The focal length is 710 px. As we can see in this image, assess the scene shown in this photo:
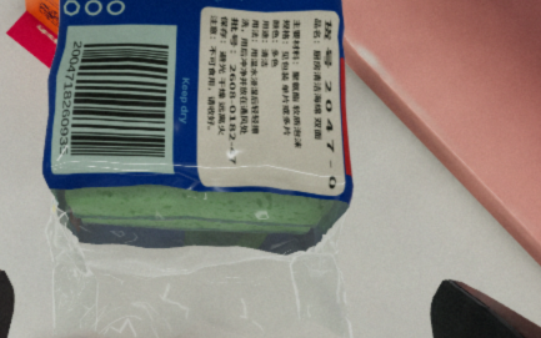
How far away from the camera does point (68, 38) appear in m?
0.179

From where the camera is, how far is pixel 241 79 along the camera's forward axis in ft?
0.592

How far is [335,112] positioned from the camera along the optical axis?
0.179 metres

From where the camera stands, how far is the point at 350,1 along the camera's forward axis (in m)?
0.438

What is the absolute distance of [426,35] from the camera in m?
0.450

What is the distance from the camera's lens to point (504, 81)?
0.460 meters

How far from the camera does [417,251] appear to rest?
434mm

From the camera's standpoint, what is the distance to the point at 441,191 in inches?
17.67
